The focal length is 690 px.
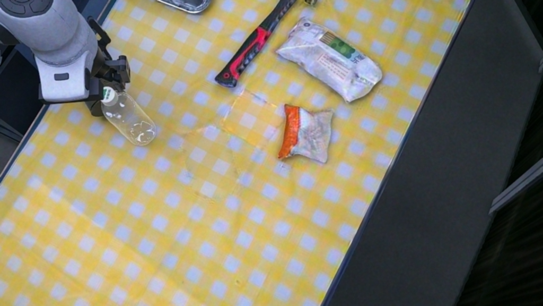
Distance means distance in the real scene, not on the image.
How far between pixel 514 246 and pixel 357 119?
483 millimetres

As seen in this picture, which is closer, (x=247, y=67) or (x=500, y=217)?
(x=247, y=67)

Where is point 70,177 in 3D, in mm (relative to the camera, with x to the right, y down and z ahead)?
(-411, 49, 1418)

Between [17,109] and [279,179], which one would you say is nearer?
[279,179]

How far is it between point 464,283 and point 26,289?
1187 millimetres

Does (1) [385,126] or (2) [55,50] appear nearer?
(2) [55,50]

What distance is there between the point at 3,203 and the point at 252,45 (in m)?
0.60

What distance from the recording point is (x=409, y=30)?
146.2cm

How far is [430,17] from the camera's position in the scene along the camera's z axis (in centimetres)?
146.7

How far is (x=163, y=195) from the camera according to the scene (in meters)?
1.40

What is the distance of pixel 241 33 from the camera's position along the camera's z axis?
1.48 m

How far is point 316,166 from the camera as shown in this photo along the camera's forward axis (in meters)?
1.39

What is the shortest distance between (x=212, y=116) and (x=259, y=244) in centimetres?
28.3

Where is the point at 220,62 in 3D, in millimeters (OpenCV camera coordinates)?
(-107, -191, 1467)

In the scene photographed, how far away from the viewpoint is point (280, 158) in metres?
1.38

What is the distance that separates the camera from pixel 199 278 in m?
1.35

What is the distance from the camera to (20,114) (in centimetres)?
164.4
